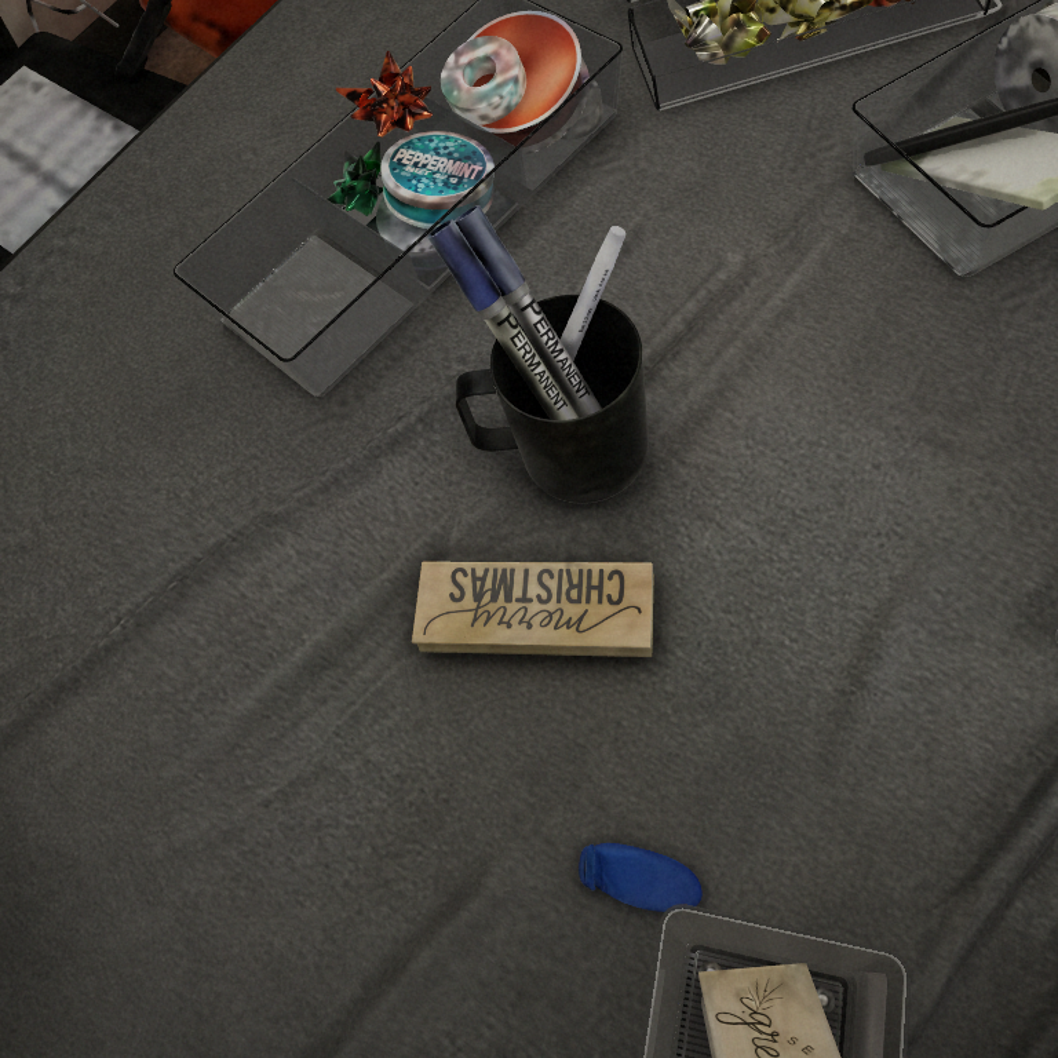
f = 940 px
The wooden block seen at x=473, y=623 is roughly 5.3 cm across.
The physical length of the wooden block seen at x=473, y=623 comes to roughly 13.6 cm.
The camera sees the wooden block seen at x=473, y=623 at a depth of 53.3 cm.
